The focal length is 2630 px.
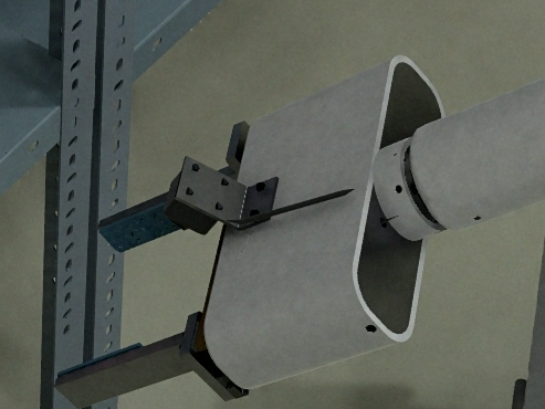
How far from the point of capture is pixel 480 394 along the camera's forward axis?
2306 millimetres

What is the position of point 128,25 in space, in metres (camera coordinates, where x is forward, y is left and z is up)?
(1.917, 0.105, 0.130)

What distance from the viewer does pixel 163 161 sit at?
247.8cm

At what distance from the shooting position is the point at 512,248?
2.433 metres

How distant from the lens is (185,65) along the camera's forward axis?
2.573 meters

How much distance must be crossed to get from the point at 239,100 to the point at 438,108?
1.269 metres

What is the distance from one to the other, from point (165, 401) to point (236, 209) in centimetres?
104.3

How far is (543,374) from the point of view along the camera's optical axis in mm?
1942

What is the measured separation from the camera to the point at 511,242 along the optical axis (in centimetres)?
243.8

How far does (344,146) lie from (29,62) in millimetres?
712

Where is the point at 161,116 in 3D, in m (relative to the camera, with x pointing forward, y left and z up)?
(2.521, 0.106, 0.084)

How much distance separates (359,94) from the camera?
1.255 metres

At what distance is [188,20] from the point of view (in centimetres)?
201.7

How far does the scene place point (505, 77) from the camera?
102.17 inches

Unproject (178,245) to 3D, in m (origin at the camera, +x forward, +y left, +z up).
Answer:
(2.403, 0.086, -0.038)
